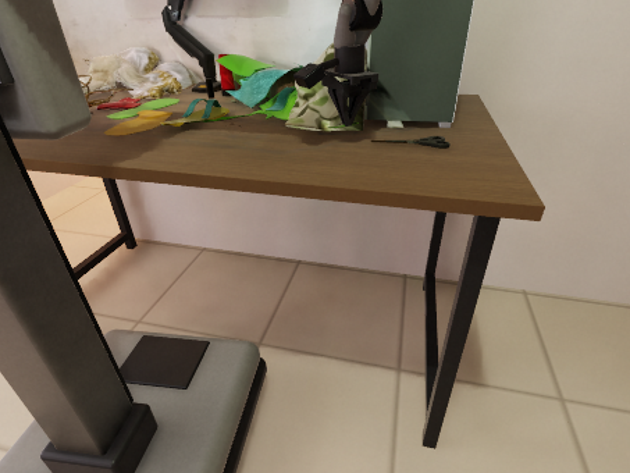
- What's the depth of the folded green sheet at <242, 66> in this frame?
(a) 6206 millimeters
(b) 1099 millimeters
(c) 3485 millimeters
(d) 1957 millimeters
- b
- From where this photo was taken, how far away is the grey handled scissors at <423, 141>?
(a) 396 millimeters
(b) 1335 millimeters
(c) 727 millimeters
- c
- What distance is the yellow sandal at <220, 111> from the camera at?
(a) 960 millimeters
(b) 444 millimeters
(c) 653 millimeters
- a
- depth from camera for the large teal glitter sheet at <252, 92>
(a) 1032 millimeters
(b) 399 millimeters
(c) 642 millimeters
- a
- Please report the distance between the lens and the surface at <41, 96>.
(a) 488 millimeters
(b) 239 millimeters
(c) 997 millimeters
- a
- Guess how far the surface at <210, 100> is from the lens.
(a) 506 millimeters
(b) 1705 millimeters
(c) 928 millimeters
- c
- Is it the surface at <328, 187> or the surface at <516, 358> that's farther from the camera?
(a) the surface at <328, 187>
(b) the surface at <516, 358>
- b
